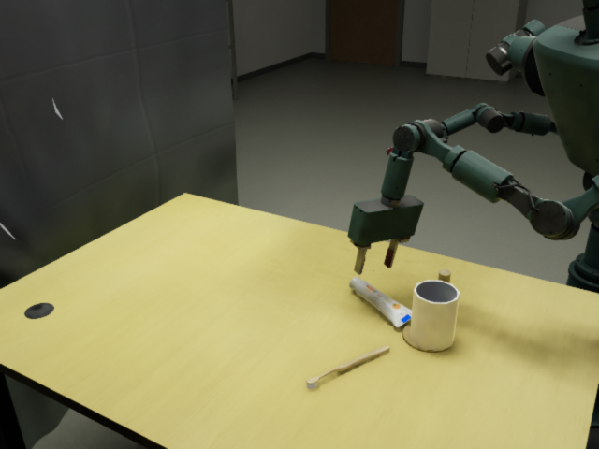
Seen from the camera, the wooden toothbrush at (314, 382) lies at a depth of 1024 millimetres.
The Euclidean distance from the white mug at (436, 332) to the white toothpaste tube at (394, 309) measures 123 millimetres.
The range from the camera to the point at (111, 27) is 1864 millimetres.
The depth of the white toothpaste tube at (394, 309) is 1196 millimetres.
